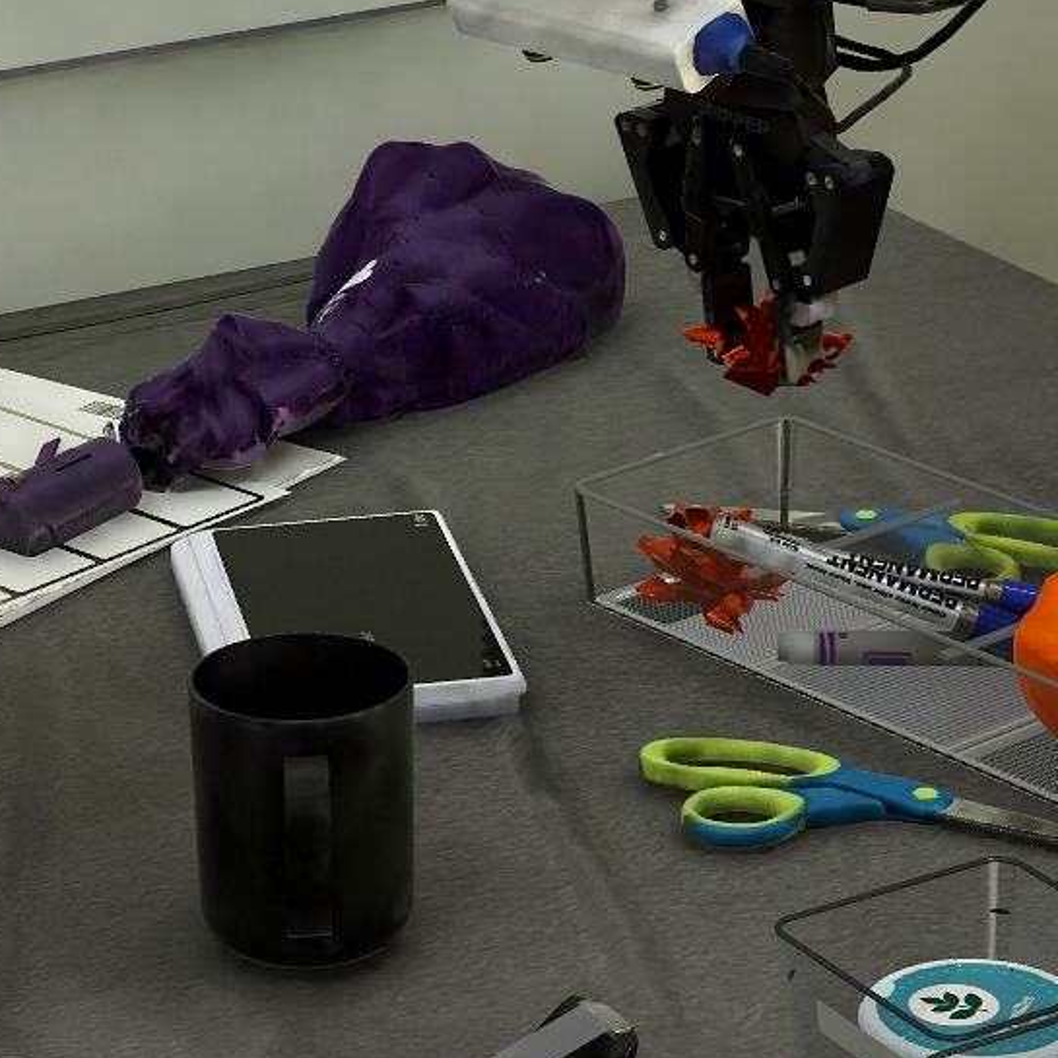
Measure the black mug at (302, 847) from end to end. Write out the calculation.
True size ≈ 12.6 cm
Endpoints: (299, 633), (305, 968)
Size in pixels = √((305 − 299)² + (968 − 633)²) = 335 px
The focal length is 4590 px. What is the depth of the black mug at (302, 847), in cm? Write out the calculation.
Distance = focal length × true size / size in pixels = 4590 × 12.6 / 335 = 172.6 cm
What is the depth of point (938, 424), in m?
2.17
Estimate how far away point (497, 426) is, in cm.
218.7
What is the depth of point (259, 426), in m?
2.12
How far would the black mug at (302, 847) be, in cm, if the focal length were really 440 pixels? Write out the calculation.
Distance = focal length × true size / size in pixels = 440 × 12.6 / 335 = 16.5 cm
